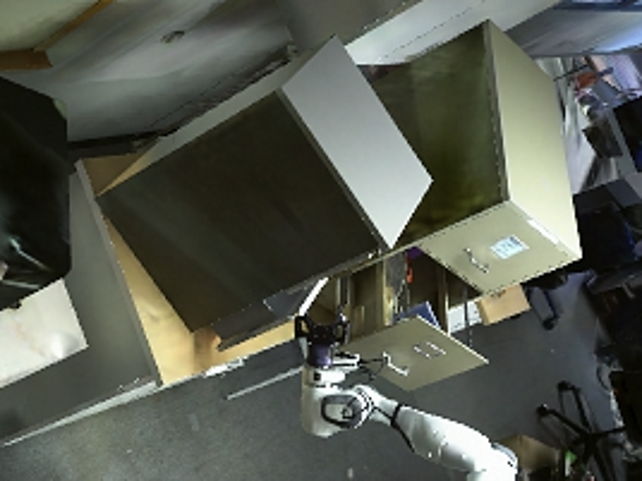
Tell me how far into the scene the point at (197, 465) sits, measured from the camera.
4.23 metres

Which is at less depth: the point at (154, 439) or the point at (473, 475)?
the point at (473, 475)

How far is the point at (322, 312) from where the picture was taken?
3.63 metres

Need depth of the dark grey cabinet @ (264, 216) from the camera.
2.83 metres

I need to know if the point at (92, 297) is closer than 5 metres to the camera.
yep

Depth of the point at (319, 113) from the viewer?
2.72 metres

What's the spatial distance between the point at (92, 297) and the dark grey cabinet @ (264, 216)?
0.58 metres

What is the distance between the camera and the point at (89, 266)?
3.07 metres

